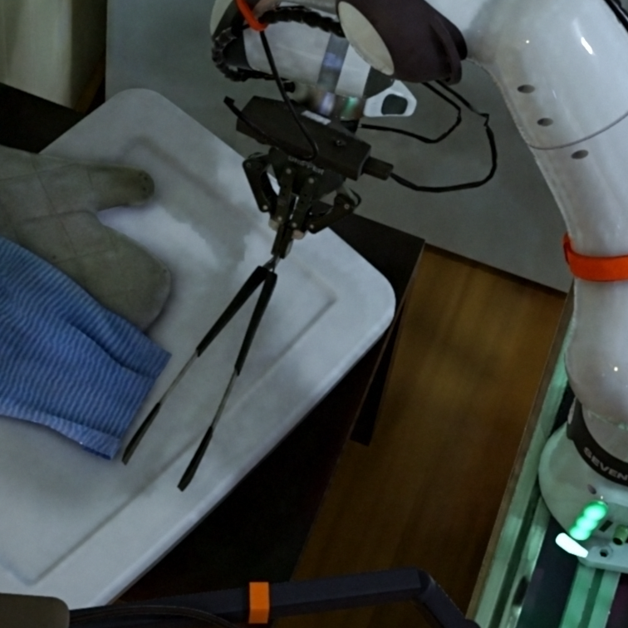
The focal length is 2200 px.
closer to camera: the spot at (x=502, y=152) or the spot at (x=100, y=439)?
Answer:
The spot at (x=100, y=439).
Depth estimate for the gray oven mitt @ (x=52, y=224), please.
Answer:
2.33 meters.
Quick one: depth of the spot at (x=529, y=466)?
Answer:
2.07 meters.
